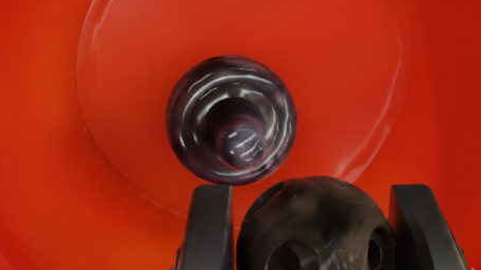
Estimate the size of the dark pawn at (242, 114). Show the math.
Physical span ≈ 3.6 cm
Edge pixels: (172, 150), (289, 91)
Apparent span = √((289 − 172)² + (150 − 91)²) = 131 px
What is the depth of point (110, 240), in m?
0.236
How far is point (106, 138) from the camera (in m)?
0.253
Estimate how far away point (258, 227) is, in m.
0.139
